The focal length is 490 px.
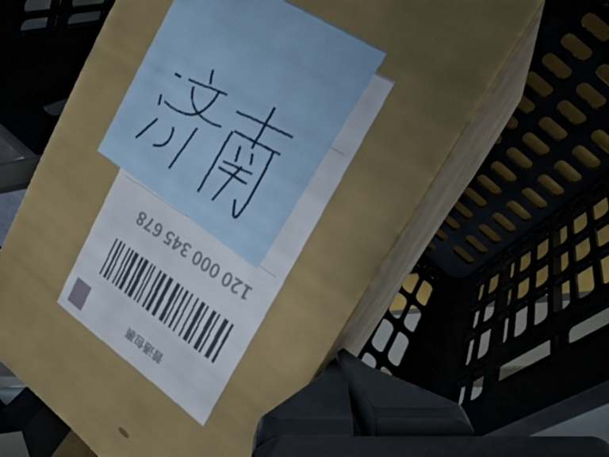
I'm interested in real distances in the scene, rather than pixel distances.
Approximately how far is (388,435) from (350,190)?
0.238 feet

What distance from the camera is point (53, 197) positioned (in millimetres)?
187

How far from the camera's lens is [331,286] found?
0.489ft

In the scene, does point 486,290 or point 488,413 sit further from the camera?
point 486,290

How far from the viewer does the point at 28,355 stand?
7.53 inches

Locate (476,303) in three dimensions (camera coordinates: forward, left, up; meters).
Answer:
(0.476, -0.167, -0.072)

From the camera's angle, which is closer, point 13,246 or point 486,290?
point 13,246

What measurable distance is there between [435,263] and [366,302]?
0.420m

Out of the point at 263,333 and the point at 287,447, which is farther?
the point at 263,333

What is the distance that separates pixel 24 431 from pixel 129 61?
16.9 cm

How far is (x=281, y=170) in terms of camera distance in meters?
0.155

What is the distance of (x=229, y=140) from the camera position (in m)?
0.162

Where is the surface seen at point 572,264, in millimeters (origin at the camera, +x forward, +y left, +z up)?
(378, -206, -28)

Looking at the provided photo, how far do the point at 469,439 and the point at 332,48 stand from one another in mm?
112

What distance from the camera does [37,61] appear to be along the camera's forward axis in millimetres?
424

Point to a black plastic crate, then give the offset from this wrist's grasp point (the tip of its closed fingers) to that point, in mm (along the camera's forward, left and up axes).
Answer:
(449, 330), offset (309, -131, -51)

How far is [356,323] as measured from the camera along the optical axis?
16.4 cm

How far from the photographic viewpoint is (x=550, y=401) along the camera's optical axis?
0.293 m
